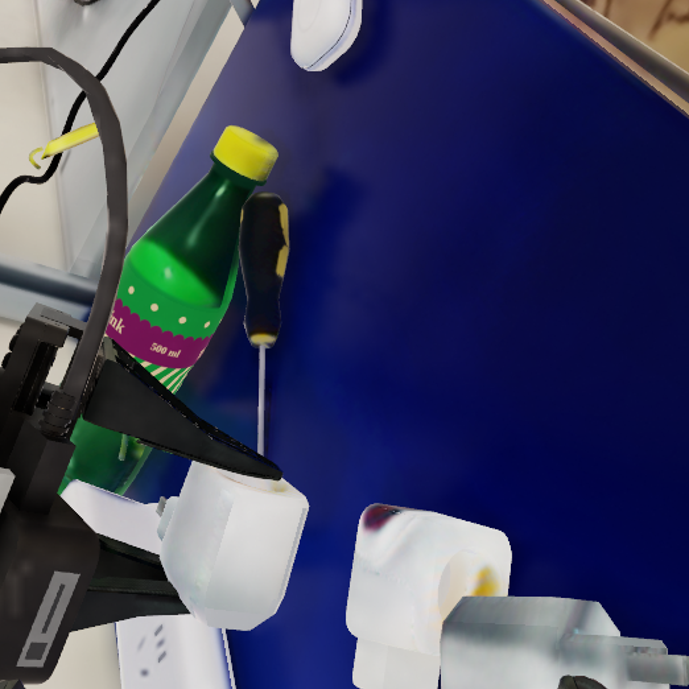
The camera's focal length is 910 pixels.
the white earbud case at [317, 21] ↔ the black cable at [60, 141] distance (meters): 0.161
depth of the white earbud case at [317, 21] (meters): 0.454
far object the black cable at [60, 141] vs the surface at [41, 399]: black cable at [60, 141]
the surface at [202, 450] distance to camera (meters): 0.308
